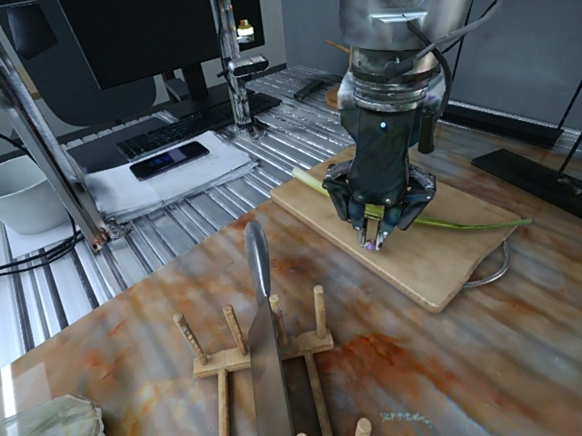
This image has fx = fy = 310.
| the scallion located at (418, 220) camera range (centimetres) | 45.8 |
| straight-line distance the spot at pixel (383, 382) to the black stand located at (514, 165) (centimetres) | 48.1 |
| range to the kitchen knife located at (275, 421) (centimetres) | 24.2 |
| the spot at pixel (192, 427) compared to the black smartphone located at (177, 160), nearer | spot at pixel (192, 427) |
| distance the wooden rack located at (203, 368) to the black keyboard located at (167, 136) (centimetres) | 61.2 |
| Distance (the black smartphone located at (177, 160), the kitchen knife located at (275, 421)) (centimetres) | 57.3 |
| the wooden rack located at (203, 368) distance to camera (centimetres) | 32.9 |
